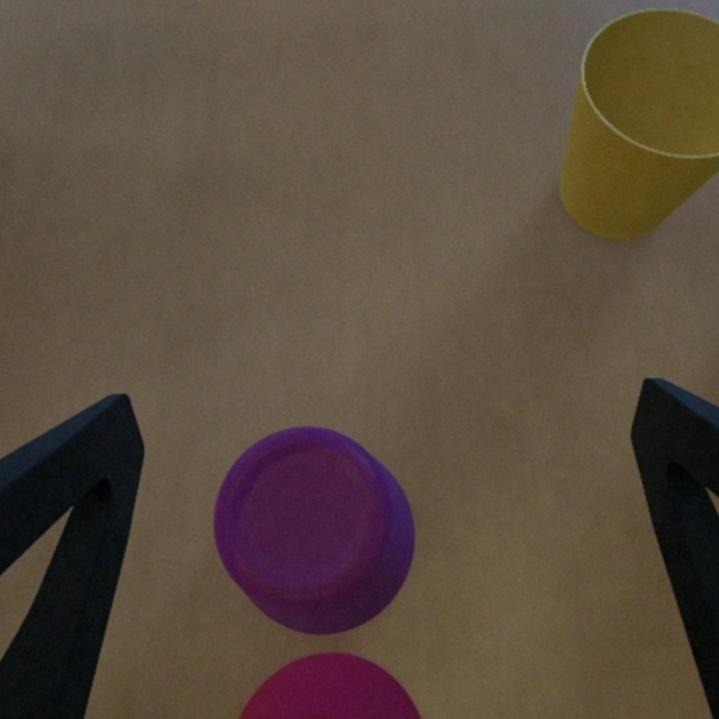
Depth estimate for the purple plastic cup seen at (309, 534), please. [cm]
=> 20.5 centimetres.
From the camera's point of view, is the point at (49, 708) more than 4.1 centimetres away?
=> Yep.
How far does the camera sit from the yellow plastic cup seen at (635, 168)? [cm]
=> 26.1 centimetres.
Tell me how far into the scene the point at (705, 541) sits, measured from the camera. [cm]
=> 10.1 centimetres.
